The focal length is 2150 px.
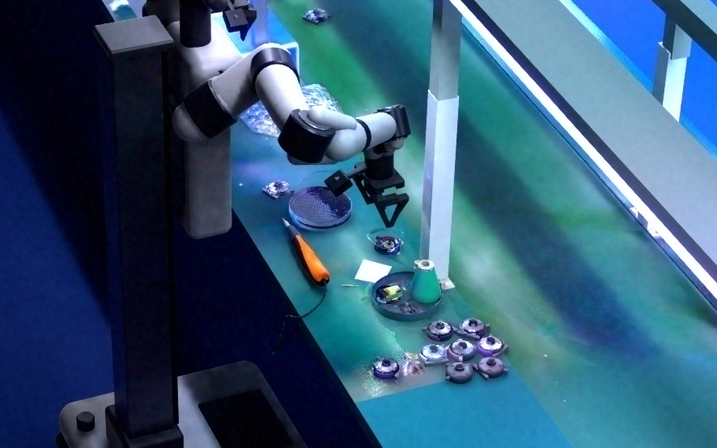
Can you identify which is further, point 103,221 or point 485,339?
point 103,221

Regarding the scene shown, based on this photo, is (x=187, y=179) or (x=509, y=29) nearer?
(x=509, y=29)

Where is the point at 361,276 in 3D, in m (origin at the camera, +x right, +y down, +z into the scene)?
(0.006, 0.105, 4.244)

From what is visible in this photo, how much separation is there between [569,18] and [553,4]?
45 mm

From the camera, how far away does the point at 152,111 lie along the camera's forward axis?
4.108m

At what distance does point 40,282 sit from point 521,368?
1828mm

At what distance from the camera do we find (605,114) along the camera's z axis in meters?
2.944

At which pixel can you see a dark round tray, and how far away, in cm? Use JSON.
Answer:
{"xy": [411, 309], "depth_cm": 414.0}

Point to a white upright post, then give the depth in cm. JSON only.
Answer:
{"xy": [445, 136], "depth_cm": 405.0}

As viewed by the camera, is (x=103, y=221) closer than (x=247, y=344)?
No

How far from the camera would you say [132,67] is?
4.036m

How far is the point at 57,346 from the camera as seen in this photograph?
5253 millimetres

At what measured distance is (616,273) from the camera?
4.278 m

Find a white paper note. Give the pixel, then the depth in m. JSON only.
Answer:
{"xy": [374, 272], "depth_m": 4.256}

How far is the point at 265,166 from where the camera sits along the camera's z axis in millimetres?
4565

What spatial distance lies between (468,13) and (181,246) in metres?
2.244

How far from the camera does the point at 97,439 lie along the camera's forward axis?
466.4 cm

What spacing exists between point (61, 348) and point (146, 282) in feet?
3.226

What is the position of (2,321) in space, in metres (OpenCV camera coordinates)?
(-0.883, 0.241, 5.330)

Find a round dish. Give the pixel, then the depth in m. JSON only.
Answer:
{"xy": [333, 210], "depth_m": 4.406}

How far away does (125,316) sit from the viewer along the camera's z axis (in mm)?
4353
